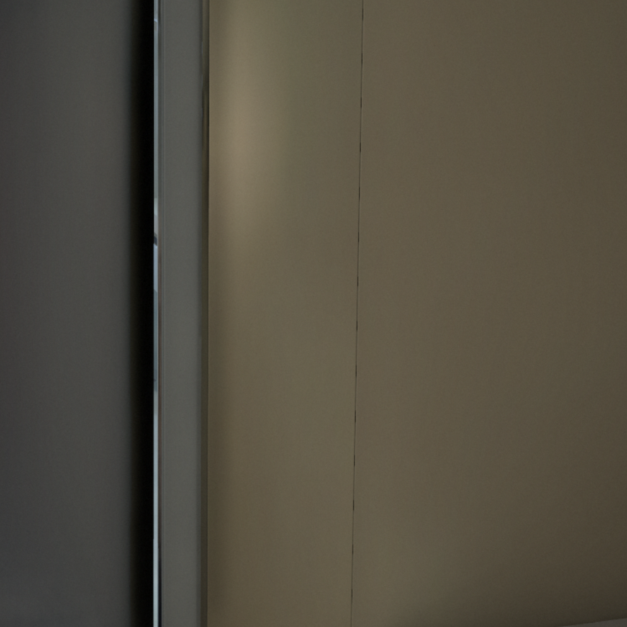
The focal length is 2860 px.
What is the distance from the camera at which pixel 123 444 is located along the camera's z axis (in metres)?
2.31

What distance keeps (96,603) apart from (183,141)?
38.0 centimetres

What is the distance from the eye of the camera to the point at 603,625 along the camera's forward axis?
252.3 cm

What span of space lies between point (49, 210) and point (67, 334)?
0.11 meters

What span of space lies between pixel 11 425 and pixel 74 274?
0.441ft

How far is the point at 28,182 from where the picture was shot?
210.5cm

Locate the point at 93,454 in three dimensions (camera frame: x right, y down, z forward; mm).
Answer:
(-174, 112, 2259)

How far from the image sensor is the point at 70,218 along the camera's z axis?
2.17 metres

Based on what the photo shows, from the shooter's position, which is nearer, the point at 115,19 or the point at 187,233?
the point at 115,19

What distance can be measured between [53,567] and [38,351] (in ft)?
0.60

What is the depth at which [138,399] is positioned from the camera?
232.1 centimetres

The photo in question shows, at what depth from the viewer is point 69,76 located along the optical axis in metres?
2.14

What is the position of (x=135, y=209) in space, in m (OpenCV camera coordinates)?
(-0.142, -0.082, 2.271)

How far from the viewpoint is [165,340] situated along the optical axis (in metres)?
2.37

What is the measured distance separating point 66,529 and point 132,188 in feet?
0.90

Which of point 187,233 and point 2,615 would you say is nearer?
point 2,615

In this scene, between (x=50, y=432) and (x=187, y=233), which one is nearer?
(x=50, y=432)

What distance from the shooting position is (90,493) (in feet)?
7.43

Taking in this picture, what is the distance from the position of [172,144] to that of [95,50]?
6.63 inches

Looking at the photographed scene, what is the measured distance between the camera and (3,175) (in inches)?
81.56

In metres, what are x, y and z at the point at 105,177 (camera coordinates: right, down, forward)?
(-0.162, -0.105, 2.216)
